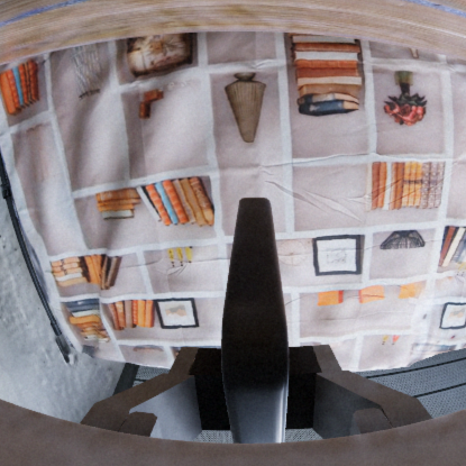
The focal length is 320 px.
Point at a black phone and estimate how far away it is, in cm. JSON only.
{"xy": [244, 307], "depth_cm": 5.5}
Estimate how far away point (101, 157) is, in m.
0.63
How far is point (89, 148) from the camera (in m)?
0.61
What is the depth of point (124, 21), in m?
0.41
